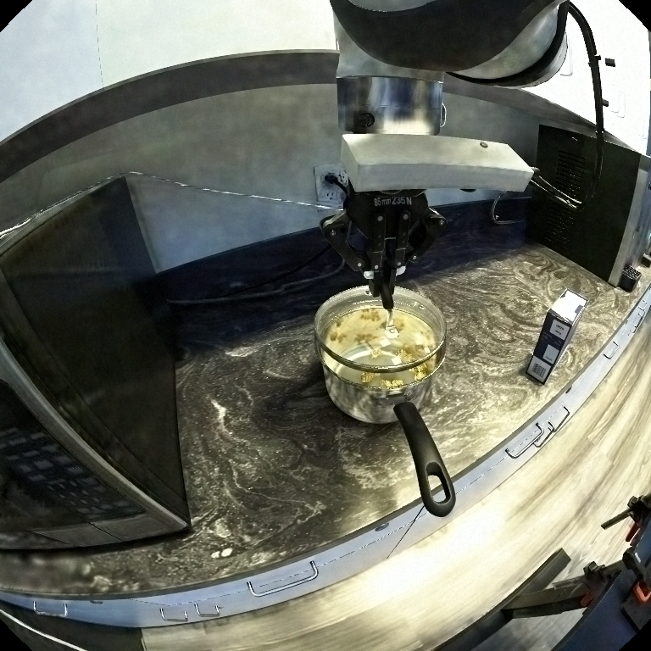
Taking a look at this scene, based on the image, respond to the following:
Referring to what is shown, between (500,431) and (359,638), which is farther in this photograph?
(359,638)

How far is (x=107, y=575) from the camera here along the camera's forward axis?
0.214 metres

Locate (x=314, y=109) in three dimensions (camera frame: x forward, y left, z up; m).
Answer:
(0.554, 0.026, 0.481)

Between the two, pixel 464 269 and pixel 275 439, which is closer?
pixel 275 439

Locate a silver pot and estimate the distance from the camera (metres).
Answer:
(342, 381), 0.353 metres

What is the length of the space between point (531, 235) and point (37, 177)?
4.631 ft

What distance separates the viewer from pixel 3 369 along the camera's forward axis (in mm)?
103

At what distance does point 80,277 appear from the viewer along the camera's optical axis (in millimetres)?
220

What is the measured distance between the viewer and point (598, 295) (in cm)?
58.6

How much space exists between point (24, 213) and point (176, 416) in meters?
0.572

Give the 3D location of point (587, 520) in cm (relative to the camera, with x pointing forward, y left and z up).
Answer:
(75.9, -114.1, -85.3)

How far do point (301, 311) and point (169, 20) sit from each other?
1.810ft

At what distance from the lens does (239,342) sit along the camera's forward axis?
562 mm

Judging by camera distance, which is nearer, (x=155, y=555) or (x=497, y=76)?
(x=497, y=76)

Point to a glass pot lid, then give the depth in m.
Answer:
(369, 338), 0.330 m

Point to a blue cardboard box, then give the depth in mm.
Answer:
(550, 340), 370 mm

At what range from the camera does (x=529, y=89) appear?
1.194 feet

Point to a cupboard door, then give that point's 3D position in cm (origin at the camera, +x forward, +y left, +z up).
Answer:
(222, 602), at (40.0, 20.7, -55.6)

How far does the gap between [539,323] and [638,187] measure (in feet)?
1.759

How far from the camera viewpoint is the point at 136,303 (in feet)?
1.235

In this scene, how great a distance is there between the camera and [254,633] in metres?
0.644
